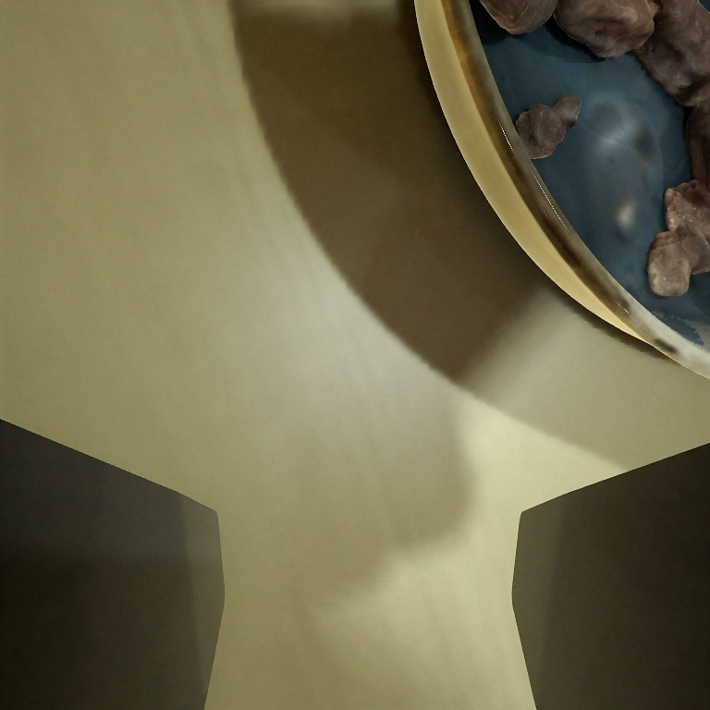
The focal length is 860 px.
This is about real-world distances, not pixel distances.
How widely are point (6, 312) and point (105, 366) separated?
18mm

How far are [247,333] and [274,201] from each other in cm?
2.6

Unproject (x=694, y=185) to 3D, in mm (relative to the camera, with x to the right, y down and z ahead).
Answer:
(84, -42, 212)

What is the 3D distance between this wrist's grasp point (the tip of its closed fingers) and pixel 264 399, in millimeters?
74

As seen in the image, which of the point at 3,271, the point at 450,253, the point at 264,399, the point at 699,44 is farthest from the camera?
the point at 699,44

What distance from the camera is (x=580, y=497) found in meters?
0.06

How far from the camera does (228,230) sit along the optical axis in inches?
6.23

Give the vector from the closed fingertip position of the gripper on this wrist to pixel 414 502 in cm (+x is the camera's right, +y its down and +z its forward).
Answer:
(1.1, 1.0, 8.5)

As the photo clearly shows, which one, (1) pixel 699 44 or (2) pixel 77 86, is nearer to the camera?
(2) pixel 77 86

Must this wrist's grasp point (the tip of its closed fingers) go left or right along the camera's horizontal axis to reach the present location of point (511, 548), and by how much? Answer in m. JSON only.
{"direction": "right", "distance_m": 0.032}

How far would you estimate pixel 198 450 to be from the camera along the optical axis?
0.493ft

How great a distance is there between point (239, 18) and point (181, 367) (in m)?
0.07

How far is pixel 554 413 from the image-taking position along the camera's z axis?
0.641 ft

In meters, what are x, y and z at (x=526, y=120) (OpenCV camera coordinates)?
(0.037, -0.051, 0.186)

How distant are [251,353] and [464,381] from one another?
1.96 inches

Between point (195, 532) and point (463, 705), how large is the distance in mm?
120

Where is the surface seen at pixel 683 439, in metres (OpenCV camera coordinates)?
(0.084, 0.022, 0.218)

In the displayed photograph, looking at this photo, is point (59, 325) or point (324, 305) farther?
point (324, 305)

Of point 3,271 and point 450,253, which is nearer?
point 3,271

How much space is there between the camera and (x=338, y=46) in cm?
17.6

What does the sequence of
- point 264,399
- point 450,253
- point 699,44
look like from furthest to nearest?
point 699,44, point 450,253, point 264,399

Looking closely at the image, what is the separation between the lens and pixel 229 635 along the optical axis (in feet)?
0.49

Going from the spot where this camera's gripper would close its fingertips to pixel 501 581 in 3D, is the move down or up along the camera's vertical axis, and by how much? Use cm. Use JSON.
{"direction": "down", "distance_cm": 2.8}

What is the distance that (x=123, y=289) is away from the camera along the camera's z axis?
147 millimetres

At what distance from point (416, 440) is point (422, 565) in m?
0.03

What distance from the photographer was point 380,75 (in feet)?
0.59

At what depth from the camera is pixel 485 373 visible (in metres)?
0.19
